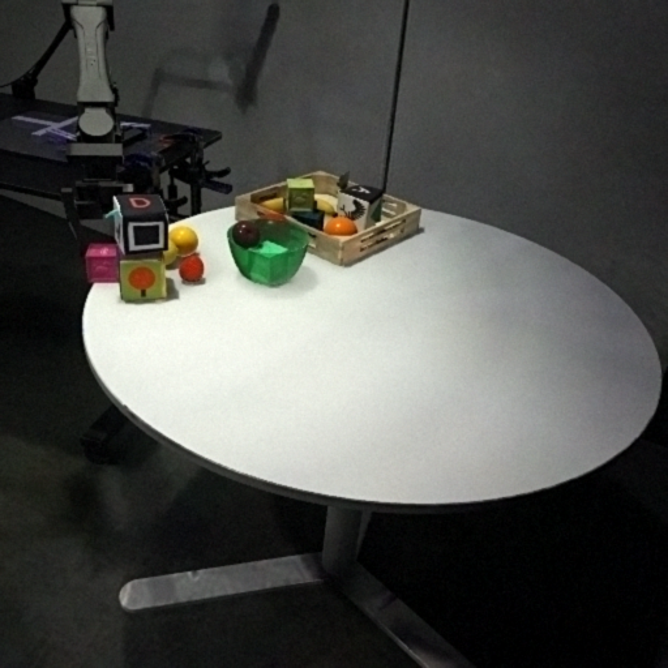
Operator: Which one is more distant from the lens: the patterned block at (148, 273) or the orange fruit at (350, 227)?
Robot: The orange fruit
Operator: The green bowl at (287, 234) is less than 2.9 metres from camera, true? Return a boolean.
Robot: True
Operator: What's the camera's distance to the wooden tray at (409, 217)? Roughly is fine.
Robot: 1.5 metres
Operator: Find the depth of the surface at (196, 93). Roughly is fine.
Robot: 2.5 metres
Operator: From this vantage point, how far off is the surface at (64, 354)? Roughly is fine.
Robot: 2.3 metres
